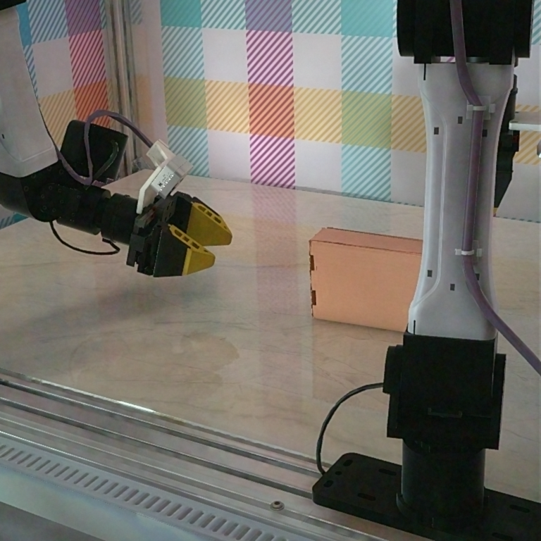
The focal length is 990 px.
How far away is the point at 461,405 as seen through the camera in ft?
2.371

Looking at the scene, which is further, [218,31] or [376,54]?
[218,31]

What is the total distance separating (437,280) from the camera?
70.7cm

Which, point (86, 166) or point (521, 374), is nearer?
point (521, 374)

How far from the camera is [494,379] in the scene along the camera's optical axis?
2.365 ft

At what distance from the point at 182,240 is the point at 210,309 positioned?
0.120m

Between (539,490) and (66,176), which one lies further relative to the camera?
(66,176)

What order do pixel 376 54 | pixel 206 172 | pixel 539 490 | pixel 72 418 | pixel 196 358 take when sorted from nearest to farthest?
pixel 539 490
pixel 72 418
pixel 196 358
pixel 376 54
pixel 206 172

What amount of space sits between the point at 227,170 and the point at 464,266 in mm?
1085

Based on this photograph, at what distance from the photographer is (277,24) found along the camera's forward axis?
1.596m

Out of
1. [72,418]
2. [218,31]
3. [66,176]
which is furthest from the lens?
[218,31]

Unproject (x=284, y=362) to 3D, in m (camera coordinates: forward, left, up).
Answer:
(1.060, -0.016, -0.099)

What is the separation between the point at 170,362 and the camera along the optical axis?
3.510 feet

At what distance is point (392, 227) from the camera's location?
1451mm

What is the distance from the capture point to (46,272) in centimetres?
132.9

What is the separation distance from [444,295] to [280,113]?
989mm

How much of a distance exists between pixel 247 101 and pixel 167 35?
190 mm

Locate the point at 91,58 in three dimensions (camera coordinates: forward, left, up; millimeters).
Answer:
(1717, 312, 369)

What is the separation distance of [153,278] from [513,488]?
24.13 inches

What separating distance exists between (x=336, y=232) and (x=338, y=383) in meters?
0.200

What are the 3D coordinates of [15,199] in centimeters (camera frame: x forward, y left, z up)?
(110.6, 28.5, 7.9)

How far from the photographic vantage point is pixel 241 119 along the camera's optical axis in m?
1.691

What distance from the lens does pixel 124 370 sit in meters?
1.055
